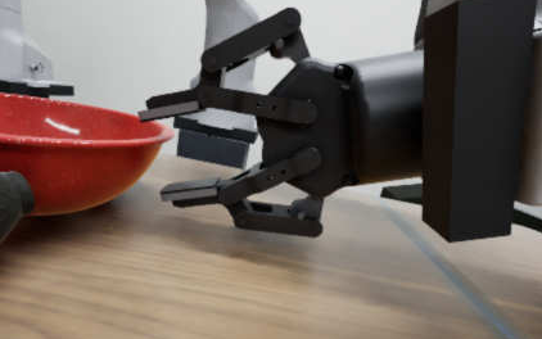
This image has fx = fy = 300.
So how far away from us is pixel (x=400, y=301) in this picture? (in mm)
165 mm
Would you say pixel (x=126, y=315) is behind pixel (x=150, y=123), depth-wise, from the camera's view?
nope
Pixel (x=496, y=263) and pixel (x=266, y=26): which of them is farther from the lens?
pixel (x=496, y=263)
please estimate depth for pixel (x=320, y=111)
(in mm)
181 mm
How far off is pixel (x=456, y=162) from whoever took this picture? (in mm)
119 mm
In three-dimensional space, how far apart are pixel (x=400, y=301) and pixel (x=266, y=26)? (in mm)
168 mm
